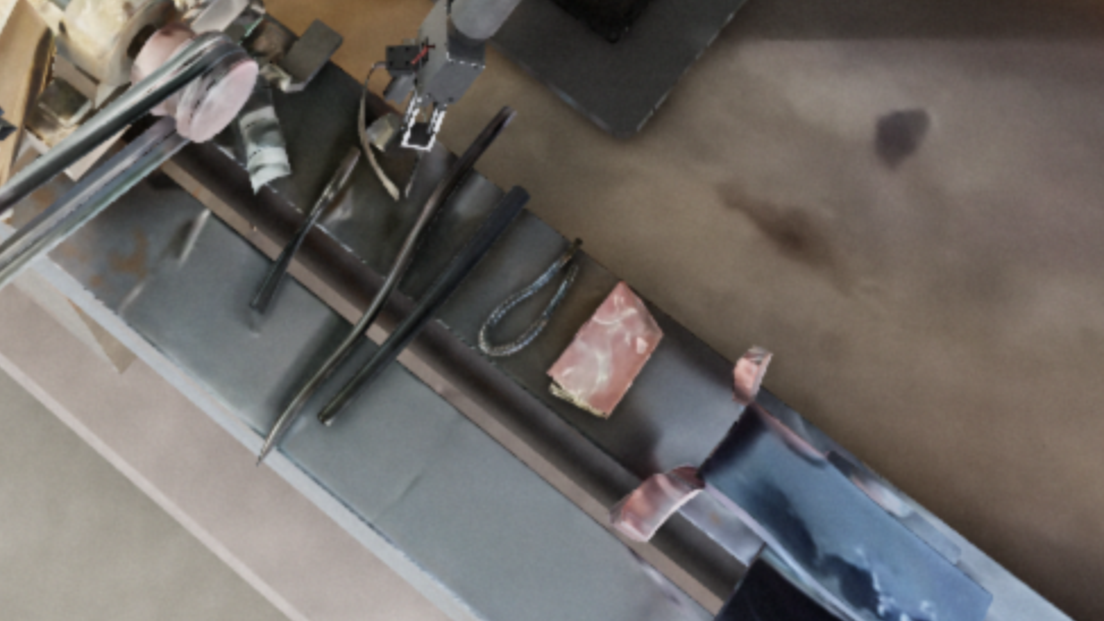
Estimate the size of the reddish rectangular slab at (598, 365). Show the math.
Physical size ≈ 12.4 cm
Edges: (571, 402), (643, 306)
Size in pixels = √((643 - 571)² + (402 - 306)²) = 120 px
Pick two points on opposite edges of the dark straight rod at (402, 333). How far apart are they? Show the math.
Physical size ≈ 32.2 cm
Edges: (324, 425), (525, 190)
Size in pixels = √((525 - 324)² + (425 - 190)²) = 309 px
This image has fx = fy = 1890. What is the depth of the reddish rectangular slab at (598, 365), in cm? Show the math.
Depth = focal length · physical size / size in pixels = 1890 · 12.4 / 120 = 195.3 cm
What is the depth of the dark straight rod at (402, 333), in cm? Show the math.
Depth = focal length · physical size / size in pixels = 1890 · 32.2 / 309 = 197.0 cm
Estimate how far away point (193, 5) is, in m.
1.78
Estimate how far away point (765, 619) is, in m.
1.83
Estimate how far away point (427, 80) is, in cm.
185.6
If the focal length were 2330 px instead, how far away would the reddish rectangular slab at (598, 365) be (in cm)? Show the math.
Depth = focal length · physical size / size in pixels = 2330 · 12.4 / 120 = 240.8 cm
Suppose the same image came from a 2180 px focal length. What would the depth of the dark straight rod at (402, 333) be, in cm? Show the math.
Depth = focal length · physical size / size in pixels = 2180 · 32.2 / 309 = 227.2 cm
